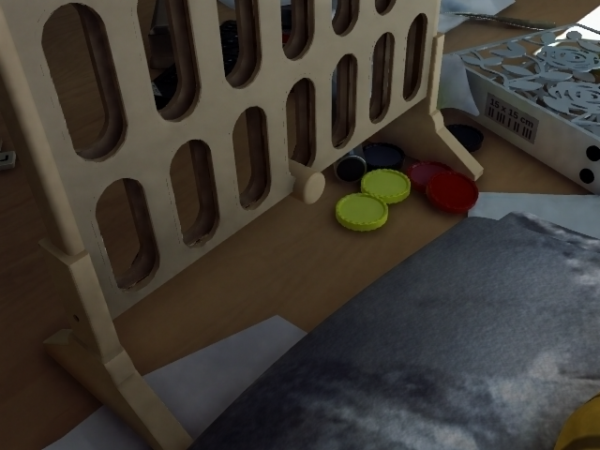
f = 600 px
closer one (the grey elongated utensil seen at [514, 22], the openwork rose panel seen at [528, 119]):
the openwork rose panel
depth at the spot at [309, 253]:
34.4 cm
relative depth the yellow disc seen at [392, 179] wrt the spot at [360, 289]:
7.0 cm
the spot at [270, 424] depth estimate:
17.3 cm
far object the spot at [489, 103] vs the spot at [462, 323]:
the spot at [489, 103]
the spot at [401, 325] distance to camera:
19.7 cm
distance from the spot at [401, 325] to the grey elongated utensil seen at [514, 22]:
49.1 cm
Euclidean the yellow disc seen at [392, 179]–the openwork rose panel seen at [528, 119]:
10.3 cm
